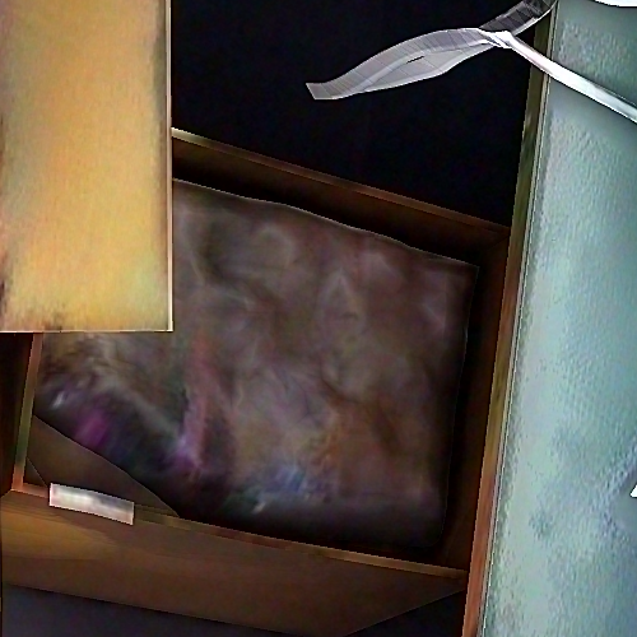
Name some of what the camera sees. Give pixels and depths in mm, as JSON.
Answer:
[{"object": "strap", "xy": [372, 65], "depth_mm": 2111}]

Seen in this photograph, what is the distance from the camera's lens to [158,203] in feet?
7.026

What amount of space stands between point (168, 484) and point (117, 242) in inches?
9.97

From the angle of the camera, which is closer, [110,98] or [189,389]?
[110,98]

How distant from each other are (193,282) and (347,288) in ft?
0.378

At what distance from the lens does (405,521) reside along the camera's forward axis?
2391 millimetres

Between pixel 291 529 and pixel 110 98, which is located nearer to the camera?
pixel 110 98

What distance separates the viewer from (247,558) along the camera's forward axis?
93.35 inches

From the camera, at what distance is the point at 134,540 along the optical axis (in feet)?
7.771

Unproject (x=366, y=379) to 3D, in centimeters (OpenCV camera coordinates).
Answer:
(3.4, 4.4, 237.2)

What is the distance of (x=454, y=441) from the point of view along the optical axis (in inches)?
96.96

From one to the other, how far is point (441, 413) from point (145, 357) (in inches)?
8.86

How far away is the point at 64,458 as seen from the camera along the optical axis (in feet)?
7.693

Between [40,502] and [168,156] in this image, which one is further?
[40,502]

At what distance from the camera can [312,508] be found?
235.7 cm

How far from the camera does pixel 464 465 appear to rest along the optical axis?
2433 mm

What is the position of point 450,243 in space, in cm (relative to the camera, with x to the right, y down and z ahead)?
(9.9, -5.6, 248.1)

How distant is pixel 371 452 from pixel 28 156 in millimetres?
333
